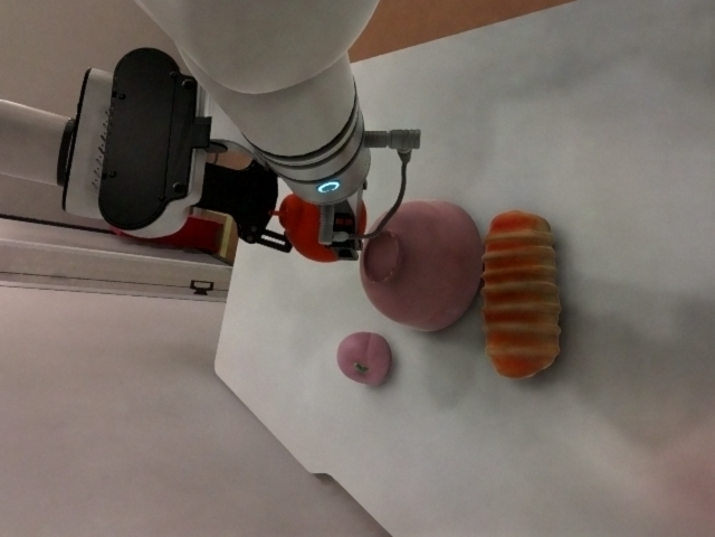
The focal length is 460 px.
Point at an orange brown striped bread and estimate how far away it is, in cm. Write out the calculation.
Position in the image: (516, 248)
Edge pixels: (518, 210), (523, 377)
Apparent size = √((523 - 518)² + (377 - 210)²) = 167 px
True size ≈ 14.1 cm
Distance from the camera = focal length · true size / apparent size = 460 · 14.1 / 167 = 38.8 cm
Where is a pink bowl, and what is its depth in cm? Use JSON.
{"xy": [446, 264], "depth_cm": 44.3}
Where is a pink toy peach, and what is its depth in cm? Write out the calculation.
Position in the image: (370, 352)
Edge pixels: (336, 358), (392, 358)
Apparent size = 392 - 336 = 56 px
True size ≈ 6.6 cm
Distance from the camera = focal length · true size / apparent size = 460 · 6.6 / 56 = 54.2 cm
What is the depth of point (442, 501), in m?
0.465
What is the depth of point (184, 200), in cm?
23.3
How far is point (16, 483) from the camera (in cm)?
50.4
